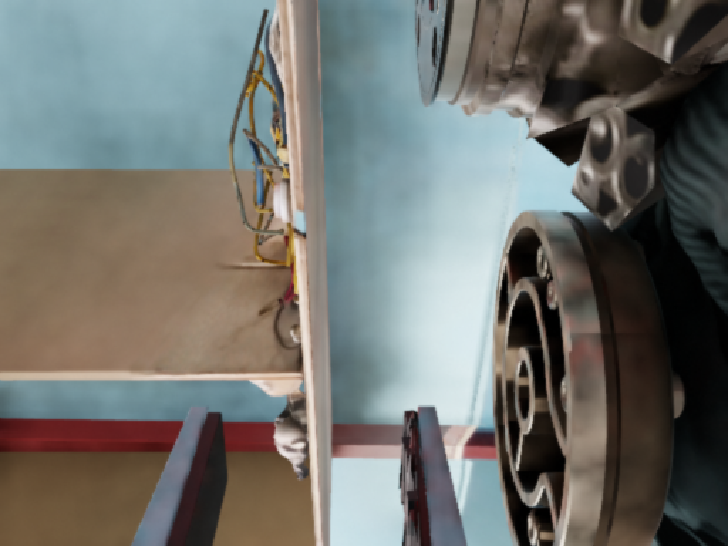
1. Guess how far the spot at pixel (686,121) is from the lens. In cm, please. Round it.
17 cm.
2. Judging from the image, how far is the round metal cover at pixel (577,398) from the spot at pixel (158,525) (cm)? Round it.
11 cm.
3. What distance separates the round metal cover at pixel (577,398) from the camera (cm)? Round it.
20 cm.
